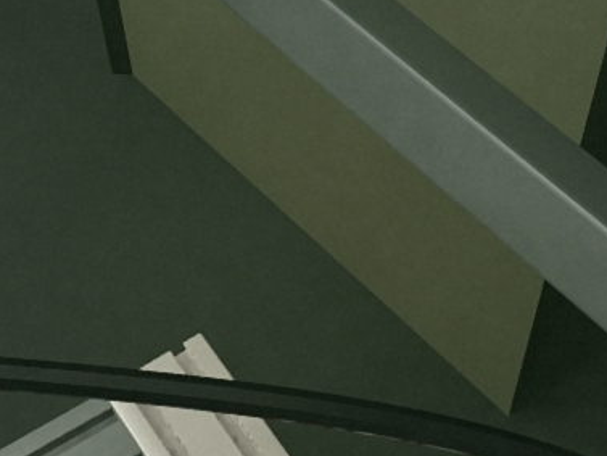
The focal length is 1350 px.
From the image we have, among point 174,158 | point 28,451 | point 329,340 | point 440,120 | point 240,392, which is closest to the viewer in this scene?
point 240,392

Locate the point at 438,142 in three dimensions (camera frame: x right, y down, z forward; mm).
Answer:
(32, -20, 313)

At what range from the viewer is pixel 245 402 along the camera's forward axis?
0.23 m

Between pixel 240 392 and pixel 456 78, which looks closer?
pixel 240 392

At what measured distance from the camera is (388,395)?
5.616ft

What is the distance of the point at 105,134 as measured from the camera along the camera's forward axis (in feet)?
6.36

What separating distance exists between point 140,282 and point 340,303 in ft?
0.88

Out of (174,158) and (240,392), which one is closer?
(240,392)

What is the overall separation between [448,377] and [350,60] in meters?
1.43

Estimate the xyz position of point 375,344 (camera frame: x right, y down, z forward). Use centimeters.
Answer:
(9.4, 15.1, 175.1)

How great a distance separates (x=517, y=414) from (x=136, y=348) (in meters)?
0.50

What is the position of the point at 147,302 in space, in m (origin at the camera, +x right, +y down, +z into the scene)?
(-0.207, 0.098, 1.791)

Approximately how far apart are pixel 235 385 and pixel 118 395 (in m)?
0.02

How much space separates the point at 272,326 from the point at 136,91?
0.44m

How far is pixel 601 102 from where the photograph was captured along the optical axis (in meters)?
1.96

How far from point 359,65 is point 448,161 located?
33 millimetres

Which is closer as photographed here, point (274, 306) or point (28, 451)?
point (28, 451)

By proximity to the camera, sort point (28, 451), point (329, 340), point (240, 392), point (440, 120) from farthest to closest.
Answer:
point (329, 340), point (28, 451), point (440, 120), point (240, 392)

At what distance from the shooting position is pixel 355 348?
174.8 cm

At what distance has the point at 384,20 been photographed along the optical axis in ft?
1.07

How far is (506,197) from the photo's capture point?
305mm

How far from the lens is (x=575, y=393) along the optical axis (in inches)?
67.25

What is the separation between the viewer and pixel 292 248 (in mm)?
1831
